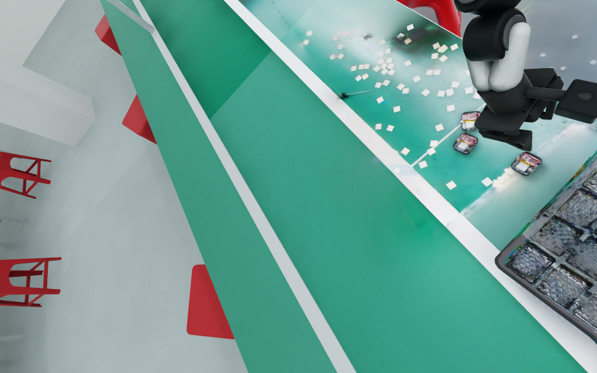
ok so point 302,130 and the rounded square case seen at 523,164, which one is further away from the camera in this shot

point 302,130

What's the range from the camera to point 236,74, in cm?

114.5 centimeters

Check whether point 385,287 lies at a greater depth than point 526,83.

yes

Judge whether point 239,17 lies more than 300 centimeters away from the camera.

no

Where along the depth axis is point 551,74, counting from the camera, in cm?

41.3 centimeters

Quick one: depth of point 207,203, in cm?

103.8 centimeters

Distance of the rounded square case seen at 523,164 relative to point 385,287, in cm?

38.0 centimeters

